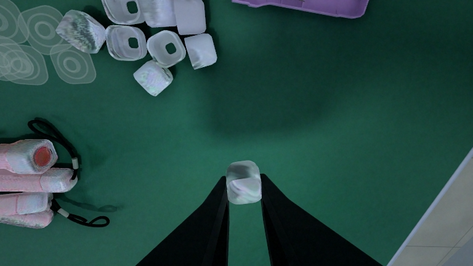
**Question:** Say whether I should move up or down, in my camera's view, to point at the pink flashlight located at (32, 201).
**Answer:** down

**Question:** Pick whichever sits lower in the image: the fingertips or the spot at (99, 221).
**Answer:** the spot at (99, 221)

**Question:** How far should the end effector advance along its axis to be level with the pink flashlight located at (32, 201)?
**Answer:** roughly 3.3 centimetres

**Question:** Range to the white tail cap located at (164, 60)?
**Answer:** roughly 13.9 centimetres

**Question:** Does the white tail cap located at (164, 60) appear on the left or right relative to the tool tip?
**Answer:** left

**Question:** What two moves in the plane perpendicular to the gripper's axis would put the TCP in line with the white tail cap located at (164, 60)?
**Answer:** 5.4 centimetres left; 6.0 centimetres up

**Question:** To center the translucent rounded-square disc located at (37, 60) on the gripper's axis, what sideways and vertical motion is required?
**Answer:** 13.8 centimetres left; 6.1 centimetres up

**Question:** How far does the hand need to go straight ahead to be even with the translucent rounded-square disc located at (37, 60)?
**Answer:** roughly 5.5 centimetres

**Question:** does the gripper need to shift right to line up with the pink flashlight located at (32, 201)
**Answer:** no

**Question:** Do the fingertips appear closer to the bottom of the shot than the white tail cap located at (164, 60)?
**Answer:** yes

